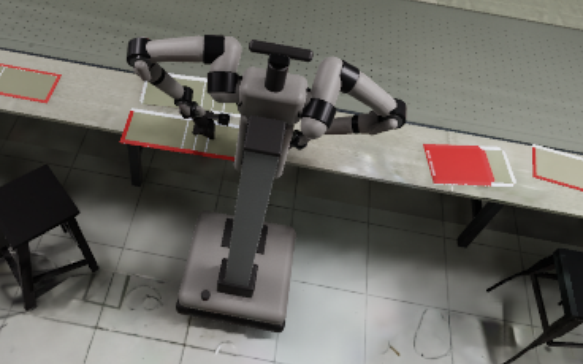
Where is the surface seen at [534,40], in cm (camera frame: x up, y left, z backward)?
(68.2, -115.7, -276.6)

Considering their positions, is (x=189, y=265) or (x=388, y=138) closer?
(x=388, y=138)

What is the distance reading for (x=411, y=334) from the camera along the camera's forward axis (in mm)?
2689

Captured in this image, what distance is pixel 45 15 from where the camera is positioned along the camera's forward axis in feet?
7.74

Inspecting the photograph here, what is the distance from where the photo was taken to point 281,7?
2.63 m

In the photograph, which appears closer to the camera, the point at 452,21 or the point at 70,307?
the point at 70,307

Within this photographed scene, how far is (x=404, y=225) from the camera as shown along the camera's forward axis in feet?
9.91

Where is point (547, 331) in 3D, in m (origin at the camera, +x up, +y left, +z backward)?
(-0.596, -1.017, -2.381)

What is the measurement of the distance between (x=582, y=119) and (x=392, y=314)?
119.7 cm

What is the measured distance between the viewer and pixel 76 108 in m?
2.10

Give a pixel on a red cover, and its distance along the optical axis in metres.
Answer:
(468, 170), 2.234 metres

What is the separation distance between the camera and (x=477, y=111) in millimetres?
2433

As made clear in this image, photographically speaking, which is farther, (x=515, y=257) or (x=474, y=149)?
(x=515, y=257)

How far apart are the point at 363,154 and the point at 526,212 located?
1.44 meters

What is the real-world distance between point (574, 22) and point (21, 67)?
2621 mm

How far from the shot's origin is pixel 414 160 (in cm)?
222.6

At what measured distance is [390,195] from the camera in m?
3.12

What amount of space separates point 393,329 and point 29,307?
165.9cm
